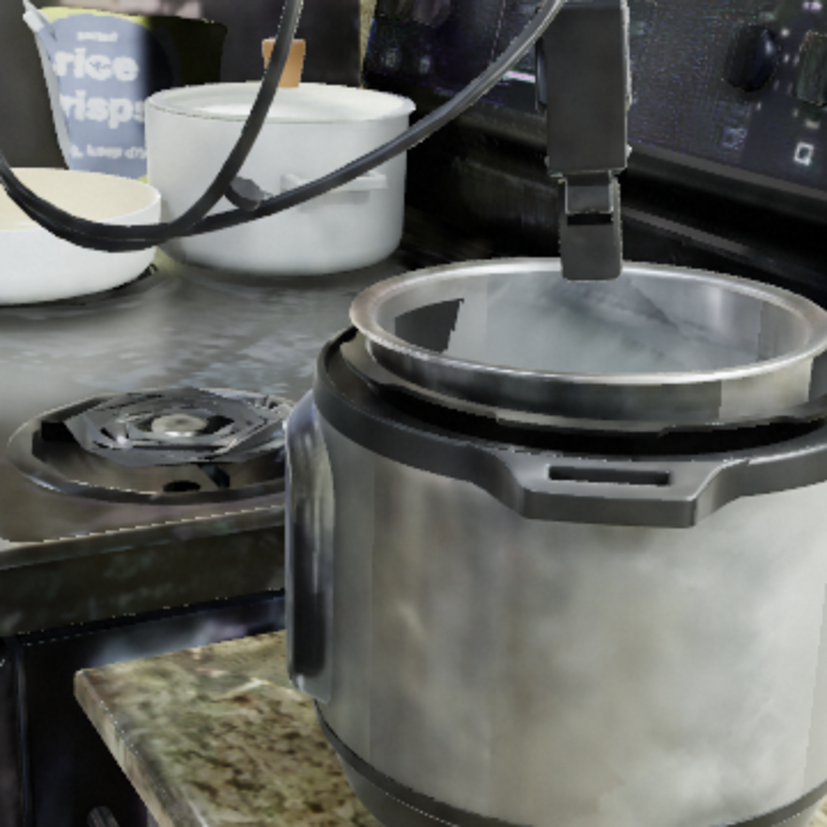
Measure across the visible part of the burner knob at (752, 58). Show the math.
Actual size ~ 4.3 cm
Edge pixels: (744, 89), (761, 25)
Size in pixels = sqrt((761 - 744)**2 + (89 - 25)**2) = 66 px
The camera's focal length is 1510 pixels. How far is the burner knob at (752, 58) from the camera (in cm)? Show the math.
Distance from the camera = focal length * actual size / size in pixels = 1510 * 4.3 / 66 = 98.4 cm
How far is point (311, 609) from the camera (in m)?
0.61
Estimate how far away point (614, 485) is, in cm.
49.5
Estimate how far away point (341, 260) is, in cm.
129.6
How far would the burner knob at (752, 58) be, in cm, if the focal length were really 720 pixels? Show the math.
Distance from the camera = focal length * actual size / size in pixels = 720 * 4.3 / 66 = 46.9 cm
